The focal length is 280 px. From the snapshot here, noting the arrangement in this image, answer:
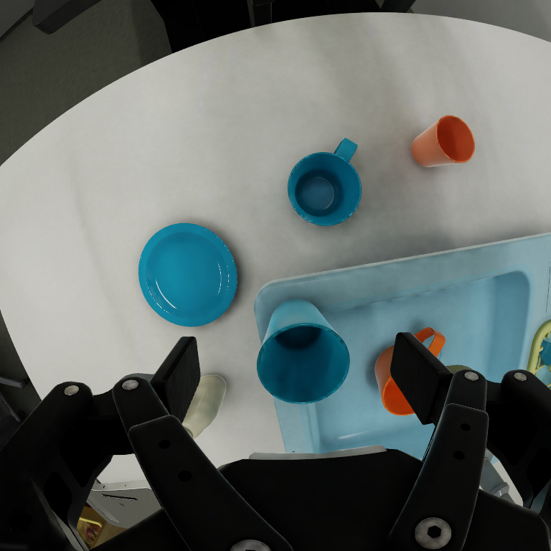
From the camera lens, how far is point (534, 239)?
0.517ft

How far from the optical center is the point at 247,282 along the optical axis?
0.255 metres

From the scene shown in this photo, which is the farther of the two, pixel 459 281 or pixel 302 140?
pixel 302 140

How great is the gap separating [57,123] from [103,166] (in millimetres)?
105

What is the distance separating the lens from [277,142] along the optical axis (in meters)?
0.229

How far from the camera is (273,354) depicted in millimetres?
149

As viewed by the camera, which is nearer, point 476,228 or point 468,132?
point 468,132

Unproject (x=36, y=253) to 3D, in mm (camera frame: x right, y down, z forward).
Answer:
(-292, -27, 252)

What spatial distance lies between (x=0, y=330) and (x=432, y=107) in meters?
1.935

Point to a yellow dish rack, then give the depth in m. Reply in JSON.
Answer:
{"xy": [543, 328], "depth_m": 0.168}

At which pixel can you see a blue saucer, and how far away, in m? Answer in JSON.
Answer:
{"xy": [176, 272], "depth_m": 0.250}

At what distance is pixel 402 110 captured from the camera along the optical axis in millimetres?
219

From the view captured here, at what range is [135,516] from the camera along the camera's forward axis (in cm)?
32.6

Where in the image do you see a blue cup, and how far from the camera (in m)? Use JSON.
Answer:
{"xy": [293, 365], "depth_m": 0.150}

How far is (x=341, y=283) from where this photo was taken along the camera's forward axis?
0.546 feet

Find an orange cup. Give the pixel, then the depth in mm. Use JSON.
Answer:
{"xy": [451, 140], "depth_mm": 198}

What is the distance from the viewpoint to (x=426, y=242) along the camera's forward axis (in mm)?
245

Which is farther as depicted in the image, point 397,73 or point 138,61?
point 138,61

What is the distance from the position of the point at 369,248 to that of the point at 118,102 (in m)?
0.296

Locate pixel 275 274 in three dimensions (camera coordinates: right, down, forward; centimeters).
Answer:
(0.0, -0.1, 25.4)

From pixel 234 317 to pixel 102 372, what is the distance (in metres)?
0.190
